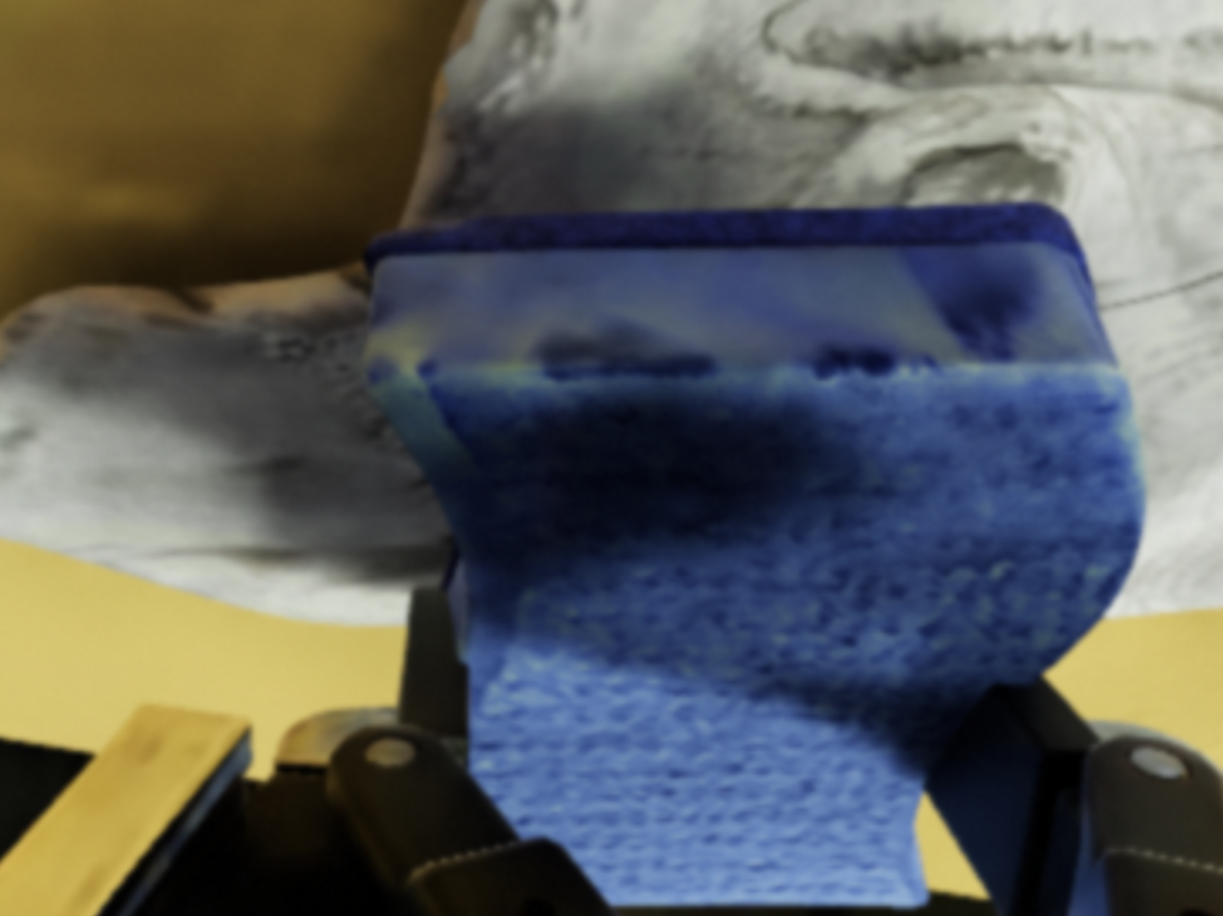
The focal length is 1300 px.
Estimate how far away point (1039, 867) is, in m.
0.13
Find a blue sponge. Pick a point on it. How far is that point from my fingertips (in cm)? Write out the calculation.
Where the fingertips would meet: pixel (682, 651), depth ~ 16.9 cm
Blue sponge: pixel (779, 412), depth ~ 11.2 cm
Ahead = object depth - fingertip depth = 11.2 - 16.9 = -5.7 cm
Right of the fingertips ~ -0.1 cm
Down from the fingertips ~ -3.1 cm
Total distance = sqrt(ahead**2 + right**2 + down**2) = sqrt((-5.7)**2 + (-0.1)**2 + (-3.1)**2) = 6.5 cm
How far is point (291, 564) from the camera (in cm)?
22.5
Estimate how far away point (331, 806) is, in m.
0.12
